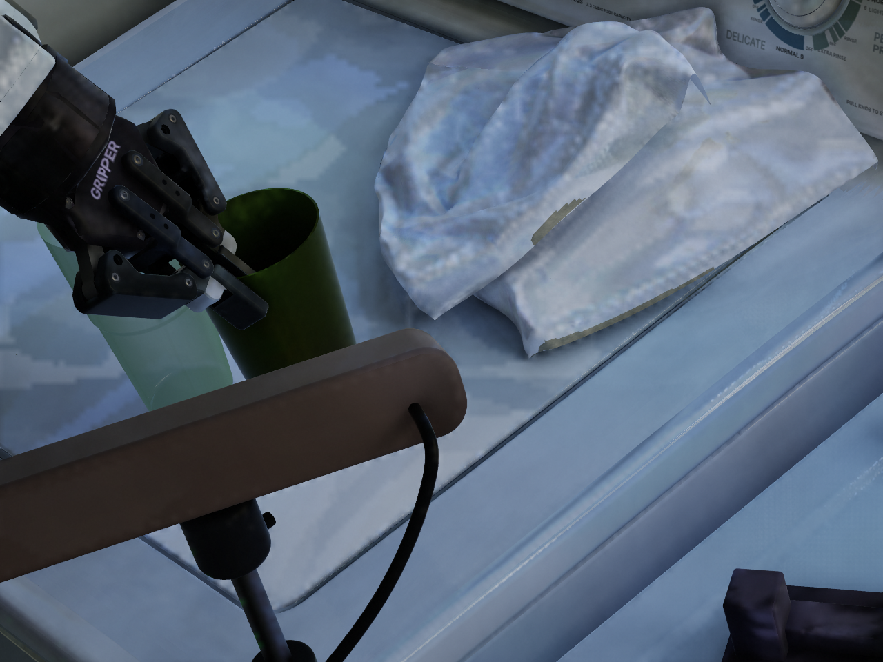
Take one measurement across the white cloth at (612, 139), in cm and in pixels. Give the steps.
Physical size ~ 25.1 cm
Opposite edges: (389, 267), (742, 66)
Apparent size = sqrt((742 - 389)**2 + (267 - 66)**2) = 406 px
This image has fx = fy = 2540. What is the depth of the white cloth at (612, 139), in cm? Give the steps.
Depth = focal length * physical size / apparent size = 2540 * 25.1 / 406 = 157.0 cm
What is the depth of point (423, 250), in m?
1.49
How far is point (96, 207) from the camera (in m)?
1.23
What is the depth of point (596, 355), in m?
1.44
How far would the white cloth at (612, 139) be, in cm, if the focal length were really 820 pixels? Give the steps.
Depth = focal length * physical size / apparent size = 820 * 25.1 / 406 = 50.7 cm
